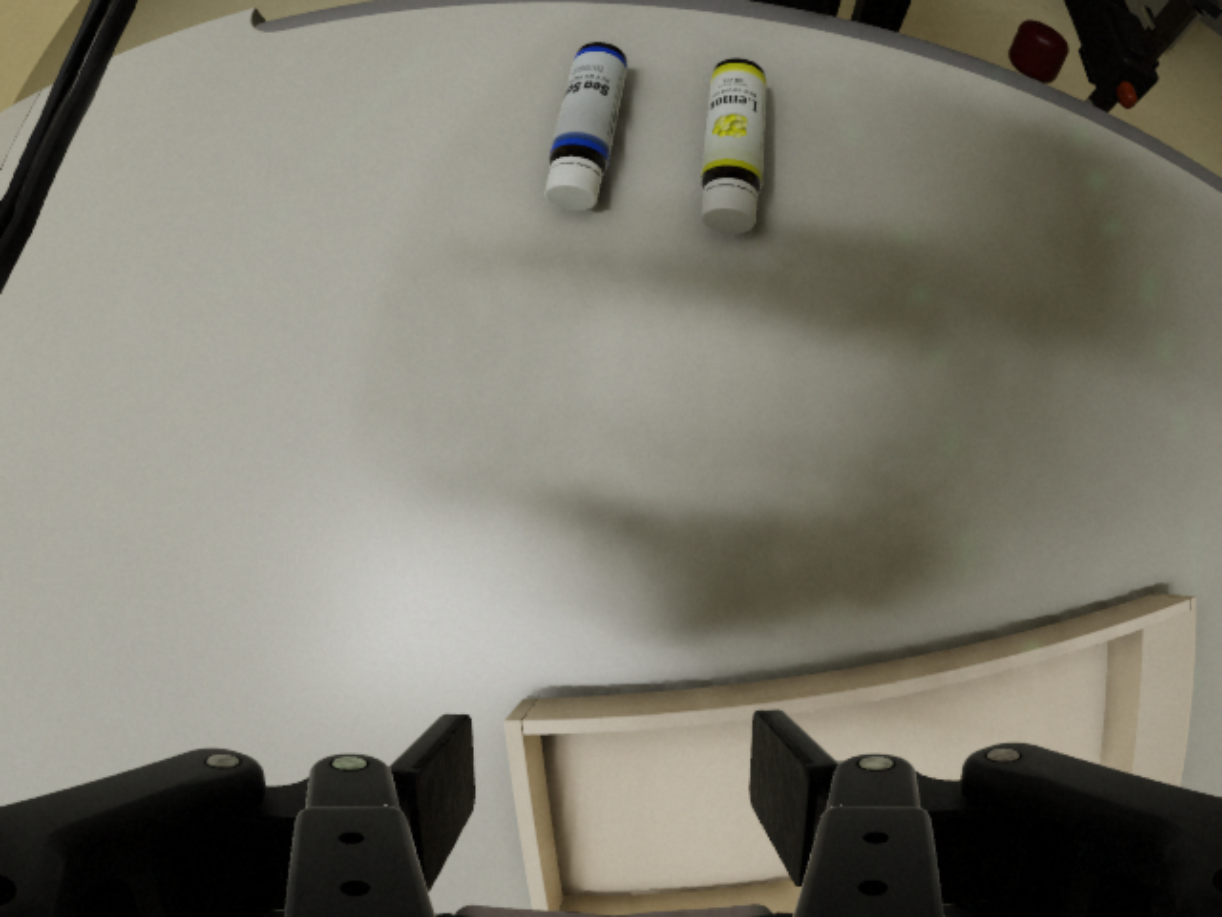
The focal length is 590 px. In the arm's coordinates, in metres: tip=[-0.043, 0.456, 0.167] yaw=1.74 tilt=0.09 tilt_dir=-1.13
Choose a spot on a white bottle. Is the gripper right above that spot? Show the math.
White bottle: at (728, 88)
Spot straight below the gripper: (634, 663)
Offset right in the picture ≈ 0.041 m
Offset up in the picture ≈ 0.217 m
Picture right, in the arm's axes = (cos(yaw), sin(yaw)) = (cos(1.74), sin(1.74)) = (-0.168, 0.986)
Picture up, in the arm's axes = (-sin(yaw), cos(yaw)) = (-0.986, -0.168)
Move = offset right · picture right + offset up · picture up = 0.041 · (-0.168, 0.986) + 0.217 · (-0.986, -0.168) = (-0.221, 0.004) m
Goal = tip + move = (-0.043, 0.456) + (-0.221, 0.004) = (-0.264, 0.460) m
Length of the move = √((-0.221)² + 0.004²) = 0.221 m
Lined up (within 0.02 m)? 0.221 ≥ 0.02, so no
